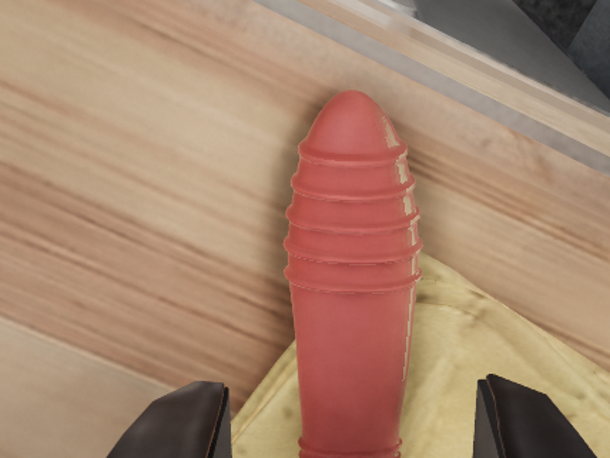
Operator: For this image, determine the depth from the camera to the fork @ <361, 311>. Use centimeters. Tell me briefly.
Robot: Somewhere near 15 cm.
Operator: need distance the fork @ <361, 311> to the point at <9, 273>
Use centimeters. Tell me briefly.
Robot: Around 7 cm.
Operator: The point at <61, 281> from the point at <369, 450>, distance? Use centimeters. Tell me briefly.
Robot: Roughly 7 cm in a straight line.
